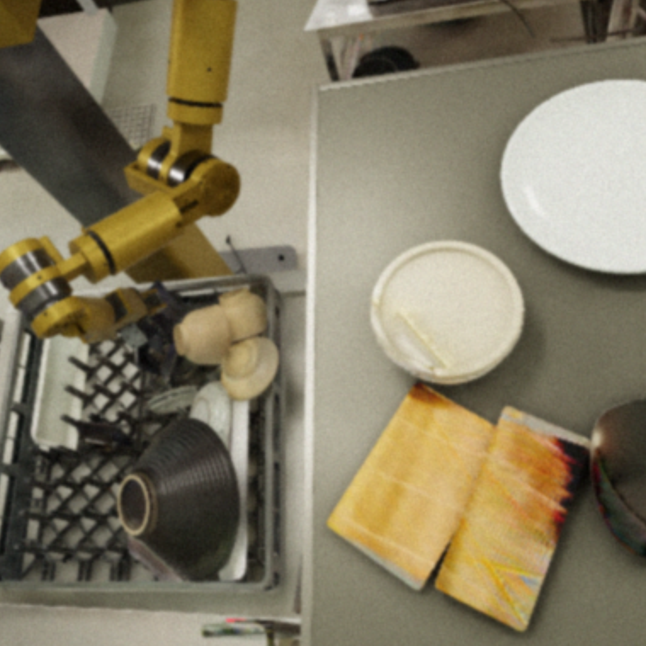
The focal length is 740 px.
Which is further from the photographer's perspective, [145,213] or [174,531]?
[174,531]

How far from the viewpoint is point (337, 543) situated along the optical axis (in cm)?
64.6

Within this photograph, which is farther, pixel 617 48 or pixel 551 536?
pixel 617 48

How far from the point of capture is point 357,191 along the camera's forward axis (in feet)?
2.51

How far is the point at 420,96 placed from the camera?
792mm

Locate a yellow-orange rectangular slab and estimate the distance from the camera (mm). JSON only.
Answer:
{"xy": [510, 561], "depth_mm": 603}

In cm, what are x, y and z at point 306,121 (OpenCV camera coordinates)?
(-5.4, -67.2, 244.8)

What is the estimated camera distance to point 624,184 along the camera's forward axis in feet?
2.31

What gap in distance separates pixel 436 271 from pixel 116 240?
1.278 feet

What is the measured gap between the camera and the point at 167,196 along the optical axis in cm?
89.5

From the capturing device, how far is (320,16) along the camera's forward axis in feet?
6.02

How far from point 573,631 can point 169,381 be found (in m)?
0.78

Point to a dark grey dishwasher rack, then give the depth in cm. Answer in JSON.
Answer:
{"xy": [12, 534], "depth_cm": 123.2}

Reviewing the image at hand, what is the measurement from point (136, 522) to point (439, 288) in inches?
24.80

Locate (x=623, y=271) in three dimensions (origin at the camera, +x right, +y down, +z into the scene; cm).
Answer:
(25.3, -4.5, 65.9)

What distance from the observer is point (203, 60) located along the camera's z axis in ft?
2.92

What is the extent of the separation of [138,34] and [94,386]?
1.98 meters

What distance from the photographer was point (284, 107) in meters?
2.49

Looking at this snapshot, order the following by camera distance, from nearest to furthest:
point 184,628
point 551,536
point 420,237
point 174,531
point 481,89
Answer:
point 551,536
point 420,237
point 481,89
point 174,531
point 184,628
